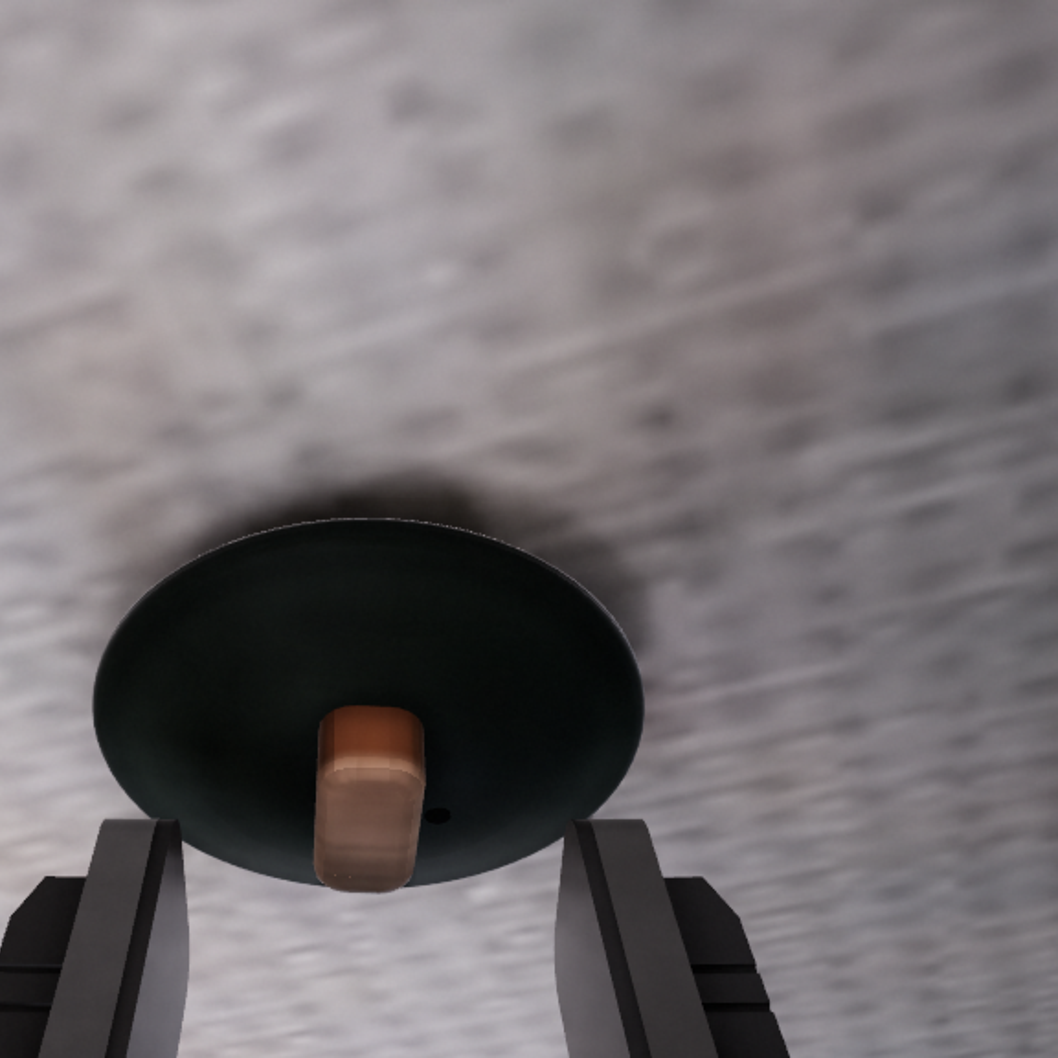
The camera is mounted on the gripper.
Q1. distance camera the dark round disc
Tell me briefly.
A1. Close to 134 mm.

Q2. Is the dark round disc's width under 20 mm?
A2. nope

